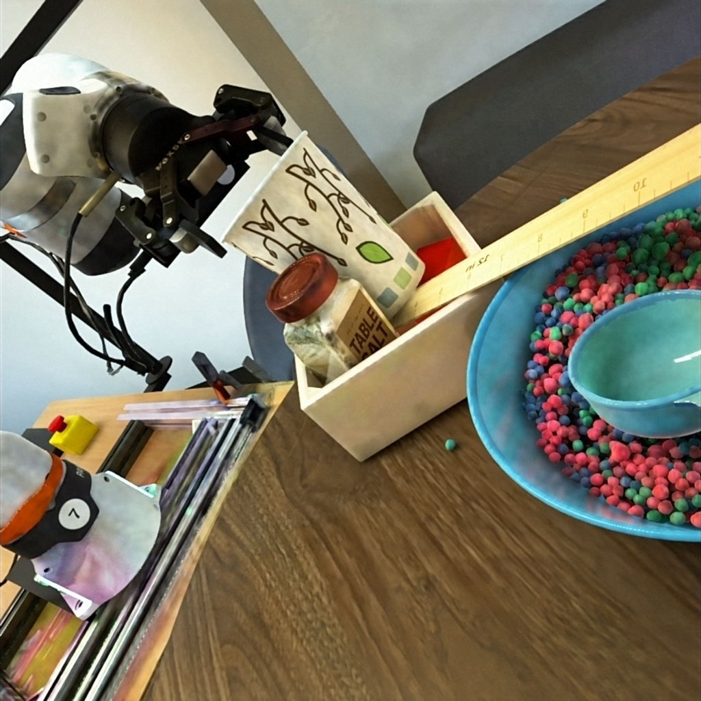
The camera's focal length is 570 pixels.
### Camera distance of the yellow wooden ruler at 581,210 (centimetres)? Leave out the unit.
24.1

### Pixel 673,47 further away than pixel 365,60?
no

### Quick one: pixel 658,514 nearer the lens than pixel 361,624?
yes

### Pixel 660,172 and pixel 99,58: which is further from the camera?
pixel 99,58

### depth from camera for pixel 74,183
(Unit: centimetres) Leave out the unit.
54.2

